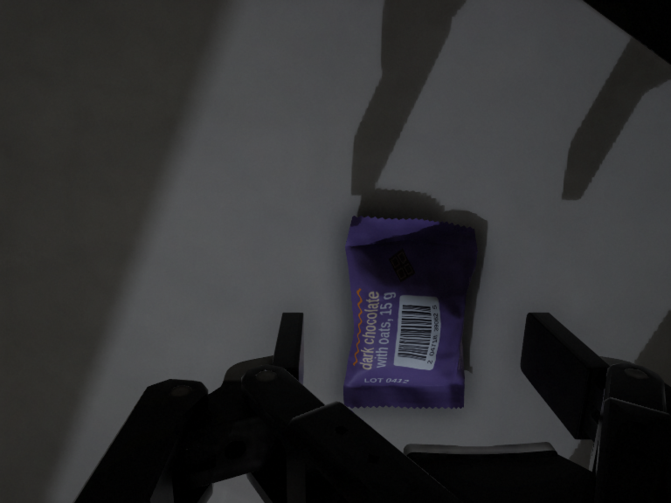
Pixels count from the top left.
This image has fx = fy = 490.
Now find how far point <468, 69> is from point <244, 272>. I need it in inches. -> Approximately 4.3 inches.
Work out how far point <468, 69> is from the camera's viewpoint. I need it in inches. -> Roughly 6.7 inches.
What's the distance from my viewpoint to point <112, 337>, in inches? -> 7.5 inches from the camera.
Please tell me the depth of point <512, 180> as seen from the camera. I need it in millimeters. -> Somewhere near 180 millimeters.
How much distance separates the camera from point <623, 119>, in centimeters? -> It's roughly 17.6 centimeters from the lens.
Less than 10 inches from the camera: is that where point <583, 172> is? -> Yes.
